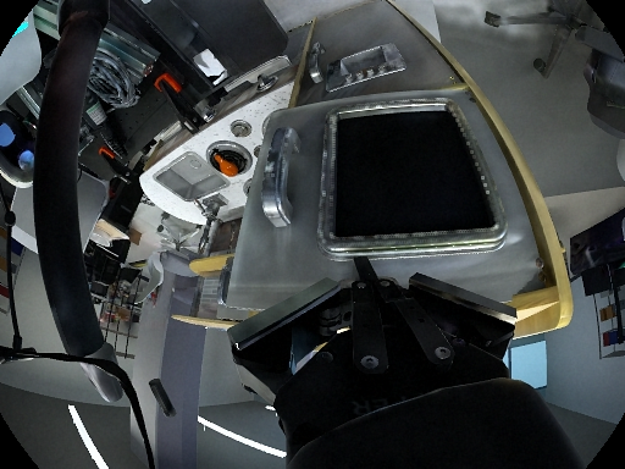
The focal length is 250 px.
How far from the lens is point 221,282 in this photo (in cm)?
55.0

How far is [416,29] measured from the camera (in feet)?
1.14

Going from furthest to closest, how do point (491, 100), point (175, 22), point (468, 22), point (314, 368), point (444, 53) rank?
point (491, 100), point (468, 22), point (444, 53), point (175, 22), point (314, 368)

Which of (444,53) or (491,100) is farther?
(491,100)

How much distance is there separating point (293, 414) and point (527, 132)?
1.64 m

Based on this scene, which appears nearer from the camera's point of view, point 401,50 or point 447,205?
point 447,205

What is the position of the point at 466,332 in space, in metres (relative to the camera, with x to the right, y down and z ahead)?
(0.068, 0.044, 0.089)

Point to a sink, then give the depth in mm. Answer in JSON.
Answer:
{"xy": [184, 183], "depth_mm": 828}

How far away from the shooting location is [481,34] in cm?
59.0

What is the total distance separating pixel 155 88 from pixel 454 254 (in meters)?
0.42

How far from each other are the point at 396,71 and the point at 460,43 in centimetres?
78.3

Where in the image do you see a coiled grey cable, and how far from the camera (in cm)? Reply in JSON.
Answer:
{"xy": [117, 64], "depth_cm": 18.1}

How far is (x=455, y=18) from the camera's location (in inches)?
22.40

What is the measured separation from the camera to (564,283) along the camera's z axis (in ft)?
0.36

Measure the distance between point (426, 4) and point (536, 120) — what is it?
0.89 metres

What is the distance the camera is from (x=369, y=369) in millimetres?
64

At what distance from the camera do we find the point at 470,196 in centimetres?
17.1

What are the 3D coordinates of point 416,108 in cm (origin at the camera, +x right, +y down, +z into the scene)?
(11.1, -13.4, 22.4)

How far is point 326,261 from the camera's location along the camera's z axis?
18.5 centimetres
